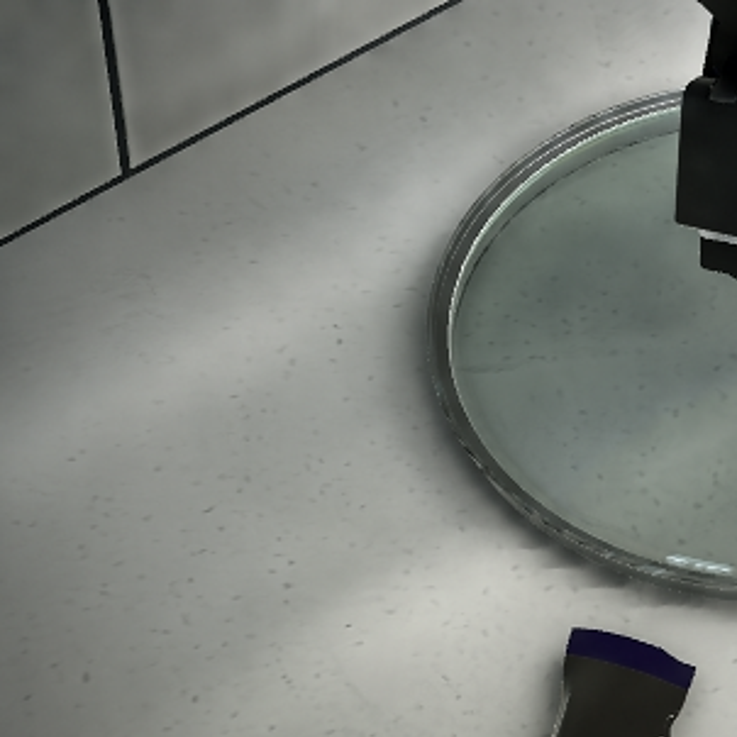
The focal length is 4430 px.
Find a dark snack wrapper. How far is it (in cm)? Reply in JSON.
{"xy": [621, 711], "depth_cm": 160.5}
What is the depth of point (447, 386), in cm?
172.0
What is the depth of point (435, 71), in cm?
185.8
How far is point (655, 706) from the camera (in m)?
1.612
